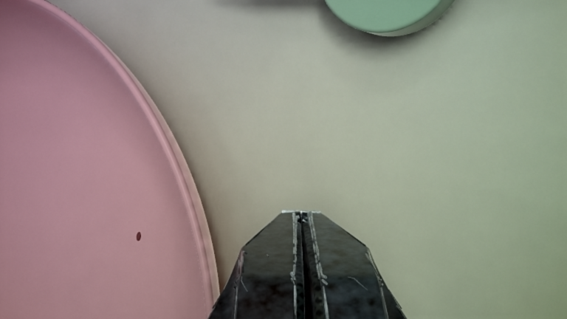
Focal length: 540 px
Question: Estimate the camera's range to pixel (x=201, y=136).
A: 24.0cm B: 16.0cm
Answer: B

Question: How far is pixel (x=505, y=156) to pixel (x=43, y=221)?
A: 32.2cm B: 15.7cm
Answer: B

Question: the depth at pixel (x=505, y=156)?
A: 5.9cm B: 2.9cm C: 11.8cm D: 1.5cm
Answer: C

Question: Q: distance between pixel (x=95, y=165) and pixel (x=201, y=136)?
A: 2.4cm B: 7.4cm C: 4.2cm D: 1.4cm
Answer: C

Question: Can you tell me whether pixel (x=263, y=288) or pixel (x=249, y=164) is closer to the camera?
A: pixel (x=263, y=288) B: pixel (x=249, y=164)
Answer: A

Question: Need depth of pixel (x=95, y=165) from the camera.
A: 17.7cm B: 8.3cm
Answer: A

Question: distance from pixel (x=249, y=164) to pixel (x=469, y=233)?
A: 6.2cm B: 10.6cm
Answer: A

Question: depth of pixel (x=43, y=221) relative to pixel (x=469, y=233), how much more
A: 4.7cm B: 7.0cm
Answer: B

